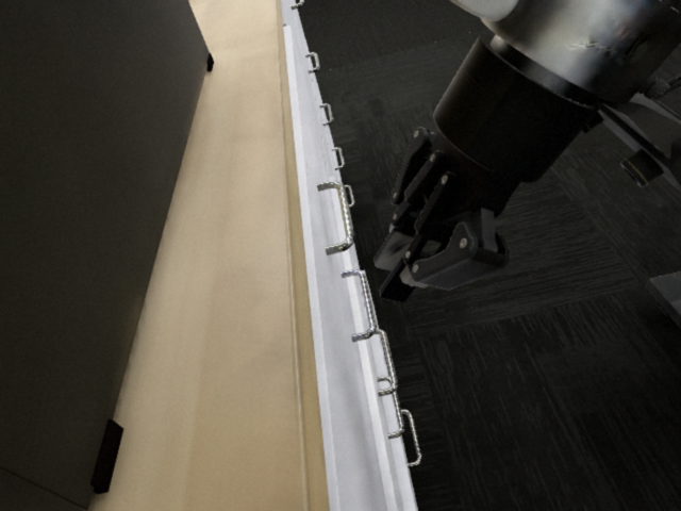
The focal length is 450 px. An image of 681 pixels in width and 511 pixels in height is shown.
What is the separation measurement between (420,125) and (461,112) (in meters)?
1.816

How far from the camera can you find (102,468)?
177 mm

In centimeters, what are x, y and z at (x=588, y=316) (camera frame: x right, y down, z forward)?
(64.1, 15.8, 115.7)

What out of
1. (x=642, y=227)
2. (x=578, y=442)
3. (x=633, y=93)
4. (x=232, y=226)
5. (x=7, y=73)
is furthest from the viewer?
(x=642, y=227)

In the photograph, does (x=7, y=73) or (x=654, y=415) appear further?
(x=654, y=415)

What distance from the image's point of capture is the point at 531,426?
3.289 ft

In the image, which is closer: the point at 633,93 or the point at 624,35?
the point at 624,35

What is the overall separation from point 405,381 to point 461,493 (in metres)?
0.282

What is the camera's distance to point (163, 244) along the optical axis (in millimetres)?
284

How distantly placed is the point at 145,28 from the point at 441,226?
256 millimetres

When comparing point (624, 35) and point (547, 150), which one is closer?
point (624, 35)

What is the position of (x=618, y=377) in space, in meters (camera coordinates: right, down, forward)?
(0.642, 0.281, 1.035)

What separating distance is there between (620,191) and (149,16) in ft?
4.964

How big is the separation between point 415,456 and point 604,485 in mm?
377

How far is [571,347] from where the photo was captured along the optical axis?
1109 millimetres

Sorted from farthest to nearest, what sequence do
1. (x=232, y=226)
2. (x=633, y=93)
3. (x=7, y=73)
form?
1. (x=232, y=226)
2. (x=633, y=93)
3. (x=7, y=73)

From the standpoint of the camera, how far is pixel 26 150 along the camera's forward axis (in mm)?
177

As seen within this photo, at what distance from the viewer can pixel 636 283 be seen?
46.95 inches

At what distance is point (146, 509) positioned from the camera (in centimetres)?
17.0

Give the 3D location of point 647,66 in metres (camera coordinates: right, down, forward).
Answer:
(0.137, -0.085, 0.201)

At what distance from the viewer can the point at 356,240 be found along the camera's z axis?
154.4 cm

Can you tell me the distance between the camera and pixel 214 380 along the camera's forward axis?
0.204 meters

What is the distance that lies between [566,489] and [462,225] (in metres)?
0.906
